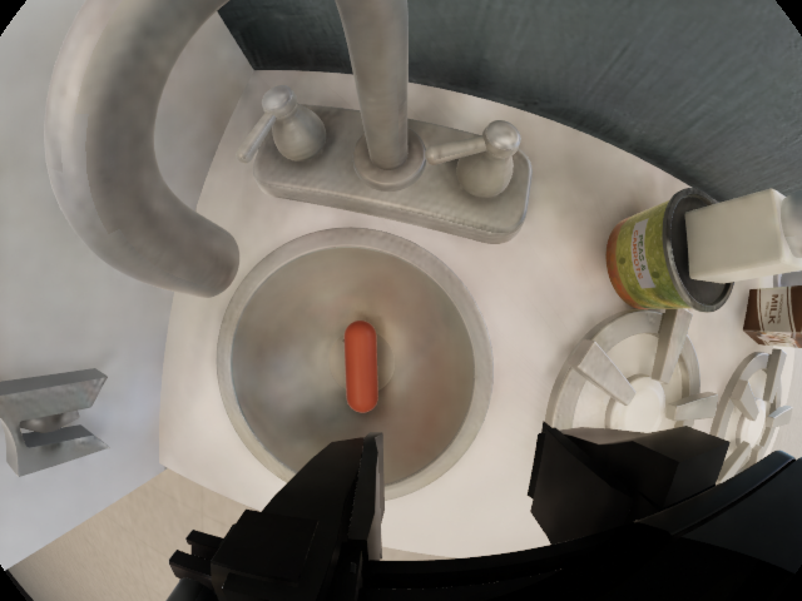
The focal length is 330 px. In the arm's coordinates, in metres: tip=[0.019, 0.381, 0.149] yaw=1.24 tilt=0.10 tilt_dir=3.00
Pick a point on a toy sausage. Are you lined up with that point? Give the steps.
Toy sausage: at (365, 369)
Where the gripper would land: (427, 368)
Gap right in the picture ≈ -0.041 m
Gap up in the picture ≈ 0.001 m
Picture right, in the arm's axes = (cos(yaw), sin(yaw)) = (cos(1.24), sin(1.24)) = (0.325, 0.946)
Picture up, in the arm's axes = (-sin(yaw), cos(yaw)) = (-0.946, 0.325)
Move = gap right × picture right + gap up × picture up = -0.041 × (0.325, 0.946) + 0.001 × (-0.946, 0.325) = (-0.014, -0.038) m
Goal = tip + move = (0.019, 0.381) + (-0.014, -0.038) = (0.005, 0.343) m
Length of the move = √((-0.014)² + (-0.038)²) = 0.040 m
Lined up (within 0.02 m)? 0.040 ≥ 0.02, so no
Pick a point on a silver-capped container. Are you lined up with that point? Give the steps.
Silver-capped container: at (729, 248)
Where the gripper would land: (427, 368)
Gap right in the picture ≈ 0.122 m
Gap up in the picture ≈ 0.064 m
Picture right, in the arm's axes = (cos(yaw), sin(yaw)) = (cos(1.24), sin(1.24)) = (0.325, 0.946)
Picture up, in the arm's axes = (-sin(yaw), cos(yaw)) = (-0.946, 0.325)
Move = gap right × picture right + gap up × picture up = 0.122 × (0.325, 0.946) + 0.064 × (-0.946, 0.325) = (-0.021, 0.136) m
Goal = tip + move = (0.019, 0.381) + (-0.021, 0.136) = (-0.002, 0.517) m
Length of the move = √((-0.021)² + 0.136²) = 0.138 m
Lined up (within 0.02 m)? 0.138 ≥ 0.02, so no
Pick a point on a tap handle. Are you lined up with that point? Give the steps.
Tap handle: at (293, 123)
Where the gripper would land: (427, 368)
Gap right in the picture ≈ -0.068 m
Gap up in the picture ≈ 0.127 m
Picture right, in the arm's axes = (cos(yaw), sin(yaw)) = (cos(1.24), sin(1.24)) = (0.325, 0.946)
Picture up, in the arm's axes = (-sin(yaw), cos(yaw)) = (-0.946, 0.325)
Move = gap right × picture right + gap up × picture up = -0.068 × (0.325, 0.946) + 0.127 × (-0.946, 0.325) = (-0.142, -0.023) m
Goal = tip + move = (0.019, 0.381) + (-0.142, -0.023) = (-0.123, 0.358) m
Length of the move = √((-0.142)² + (-0.023)²) = 0.144 m
Lined up (within 0.02 m)? 0.144 ≥ 0.02, so no
